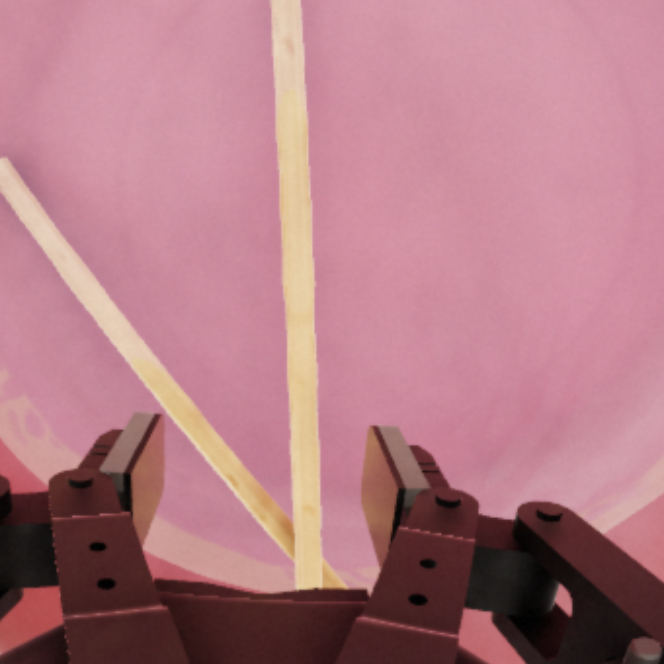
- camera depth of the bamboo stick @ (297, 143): 20.1 cm
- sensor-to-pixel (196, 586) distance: 8.6 cm
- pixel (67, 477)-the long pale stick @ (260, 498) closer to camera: pixel (67, 477)
